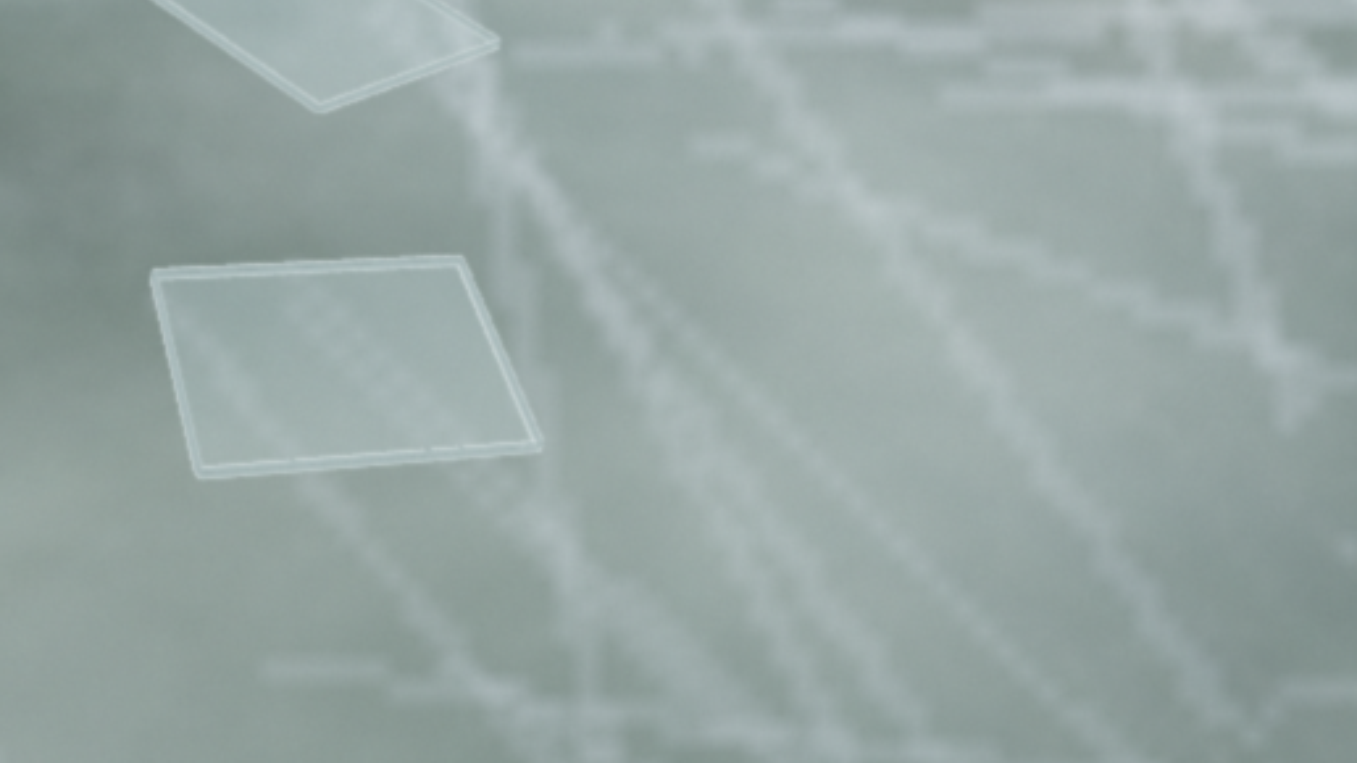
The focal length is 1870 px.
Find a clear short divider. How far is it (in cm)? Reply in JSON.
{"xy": [319, 374], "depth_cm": 28.0}
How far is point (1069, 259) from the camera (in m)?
0.340
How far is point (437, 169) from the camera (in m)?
0.331
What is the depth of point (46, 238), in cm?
29.8
